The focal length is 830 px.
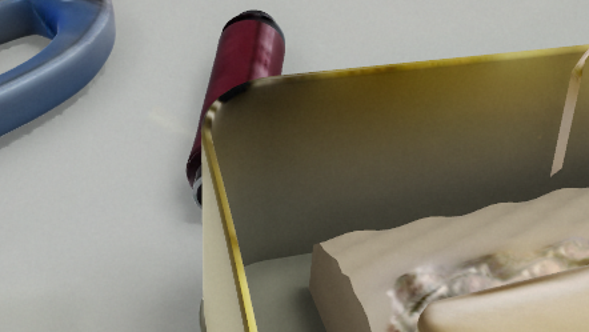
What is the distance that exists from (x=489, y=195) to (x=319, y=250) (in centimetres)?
4.0

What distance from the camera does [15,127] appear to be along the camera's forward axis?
0.181m

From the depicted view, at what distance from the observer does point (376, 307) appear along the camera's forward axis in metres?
0.126

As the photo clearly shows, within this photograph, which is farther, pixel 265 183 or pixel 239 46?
pixel 239 46

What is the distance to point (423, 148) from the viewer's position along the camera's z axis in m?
0.150

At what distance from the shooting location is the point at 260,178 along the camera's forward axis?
0.474 ft

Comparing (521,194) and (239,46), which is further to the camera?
(239,46)

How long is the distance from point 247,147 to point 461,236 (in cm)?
3.9

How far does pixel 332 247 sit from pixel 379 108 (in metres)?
0.025

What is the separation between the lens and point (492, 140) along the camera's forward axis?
15.3cm

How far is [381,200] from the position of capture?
15.7 cm

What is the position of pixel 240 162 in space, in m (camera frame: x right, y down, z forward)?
(-0.009, -0.001, 0.139)

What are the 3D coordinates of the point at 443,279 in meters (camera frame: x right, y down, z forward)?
(0.023, 0.018, 0.132)

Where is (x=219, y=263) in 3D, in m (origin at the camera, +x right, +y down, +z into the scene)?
(-0.010, 0.013, 0.116)

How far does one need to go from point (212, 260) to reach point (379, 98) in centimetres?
3.9

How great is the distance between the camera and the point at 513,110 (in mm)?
149

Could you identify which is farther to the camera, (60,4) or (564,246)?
(60,4)

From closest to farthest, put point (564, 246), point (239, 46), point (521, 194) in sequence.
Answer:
point (564, 246), point (521, 194), point (239, 46)

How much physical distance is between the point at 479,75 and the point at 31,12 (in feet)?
0.391

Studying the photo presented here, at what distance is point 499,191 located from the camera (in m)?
0.164

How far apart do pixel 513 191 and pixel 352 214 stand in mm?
34

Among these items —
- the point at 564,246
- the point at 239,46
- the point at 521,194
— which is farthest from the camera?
the point at 239,46

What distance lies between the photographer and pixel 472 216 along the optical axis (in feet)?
0.490
